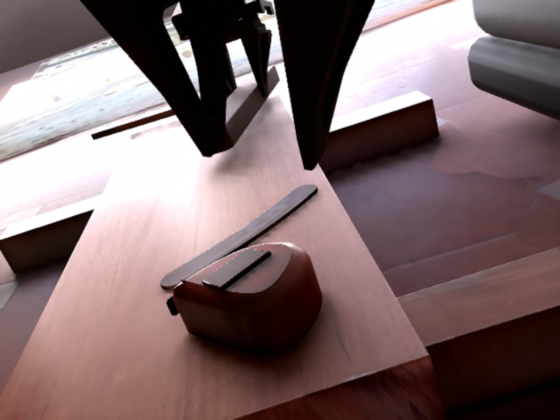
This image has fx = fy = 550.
Question: How far does the camera sit from the red tape measure at x=250, y=311?
1: 502 mm
2: 1005 mm
3: 251 mm
4: 2012 mm
Answer: 3

Question: The wooden beam at x=415, y=109 closer than 360 mm to the lens?
1: No
2: Yes
Answer: 1

Question: How far is the red tape measure at x=250, y=311 to the point at x=168, y=206?
1: 246 mm
2: 649 mm
3: 152 mm
4: 400 mm
Answer: 1

Question: what is distance of the point at x=349, y=138 to the camera
1: 495 mm
2: 1048 mm
3: 340 mm
4: 720 mm
Answer: 4

Question: ok so the point at x=168, y=206 and the point at x=420, y=95, which one is further away from the camera in this shot
1: the point at x=168, y=206
2: the point at x=420, y=95
Answer: 2

Question: What is the distance between the camera and the point at x=10, y=398?
1: 292 mm
2: 473 mm
3: 768 mm
Answer: 1

Question: Need depth of the long flat strip at x=255, y=227 from the camera.
1: 1200 mm
2: 382 mm
3: 677 mm
Answer: 2

